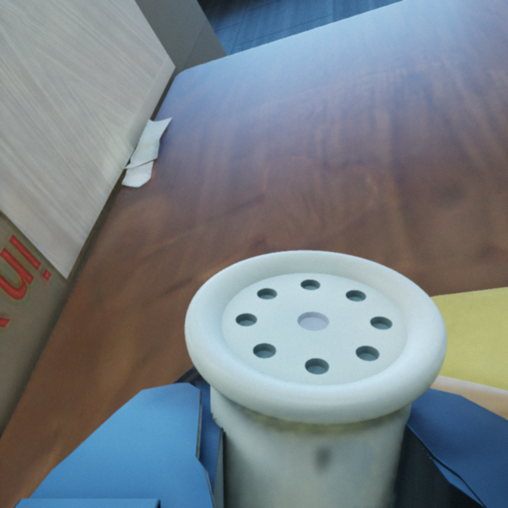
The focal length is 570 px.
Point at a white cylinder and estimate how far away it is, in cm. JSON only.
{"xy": [338, 327], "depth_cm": 6.6}
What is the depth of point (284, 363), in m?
0.060
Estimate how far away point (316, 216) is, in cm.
29.6
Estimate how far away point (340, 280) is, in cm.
7.5
